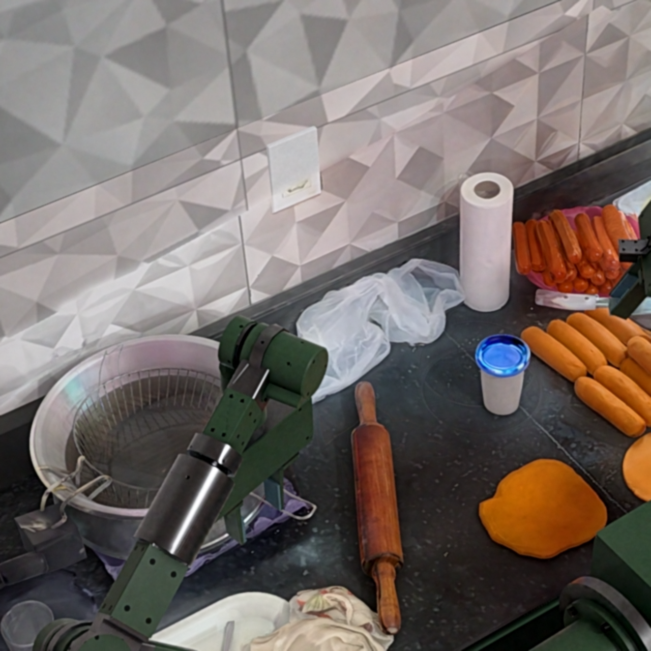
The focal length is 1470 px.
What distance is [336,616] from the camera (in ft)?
5.88

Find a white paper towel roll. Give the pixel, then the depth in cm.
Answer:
[491,193], 214.7 cm

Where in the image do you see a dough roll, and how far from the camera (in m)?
(626, 420), 2.014 m

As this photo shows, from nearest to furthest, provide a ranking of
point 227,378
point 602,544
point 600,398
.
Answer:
1. point 227,378
2. point 602,544
3. point 600,398

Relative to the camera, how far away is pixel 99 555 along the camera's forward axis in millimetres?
1886

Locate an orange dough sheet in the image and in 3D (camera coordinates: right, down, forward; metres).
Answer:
(524, 515), at (0.260, 0.250, 1.928)

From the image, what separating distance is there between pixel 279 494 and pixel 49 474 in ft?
1.17

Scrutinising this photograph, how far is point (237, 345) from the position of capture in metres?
1.41

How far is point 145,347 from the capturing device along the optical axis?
1992mm

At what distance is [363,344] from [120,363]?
36.2cm

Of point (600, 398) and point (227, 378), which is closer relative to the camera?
point (227, 378)

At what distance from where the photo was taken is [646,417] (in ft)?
6.64

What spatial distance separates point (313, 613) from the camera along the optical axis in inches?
70.83

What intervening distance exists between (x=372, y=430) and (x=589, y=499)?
0.990 ft

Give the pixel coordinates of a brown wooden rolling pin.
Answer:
[370, 476]

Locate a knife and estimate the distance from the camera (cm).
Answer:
(551, 301), 195.0 cm

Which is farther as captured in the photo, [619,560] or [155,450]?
[155,450]

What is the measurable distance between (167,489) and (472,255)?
922 millimetres

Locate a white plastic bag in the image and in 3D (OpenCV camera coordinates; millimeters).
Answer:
(352, 338), at (39, 19, 2123)

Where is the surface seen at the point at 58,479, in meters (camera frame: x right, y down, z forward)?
(-0.333, 0.193, 1.838)

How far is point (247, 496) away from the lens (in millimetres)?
1874

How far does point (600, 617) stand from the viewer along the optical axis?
151.2cm

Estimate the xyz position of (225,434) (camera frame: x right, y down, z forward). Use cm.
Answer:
(-9.3, 10.2, 137.2)
